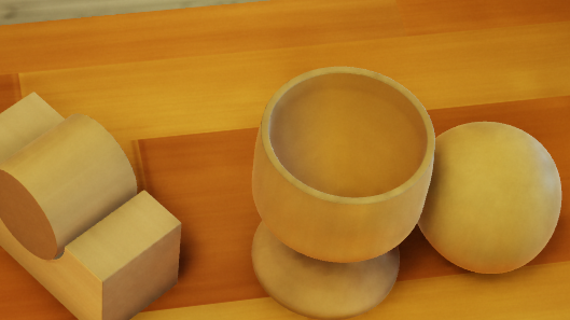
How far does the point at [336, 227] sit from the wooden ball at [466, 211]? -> approx. 4.4 cm
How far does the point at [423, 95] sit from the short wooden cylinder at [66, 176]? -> approx. 13.2 cm
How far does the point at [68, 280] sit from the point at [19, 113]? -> approx. 5.0 cm
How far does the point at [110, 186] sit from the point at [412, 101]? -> approx. 8.3 cm
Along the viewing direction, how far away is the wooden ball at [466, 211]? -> approx. 50.3 cm
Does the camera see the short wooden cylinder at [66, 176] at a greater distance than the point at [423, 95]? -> no
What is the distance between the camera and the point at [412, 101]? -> approx. 49.2 cm
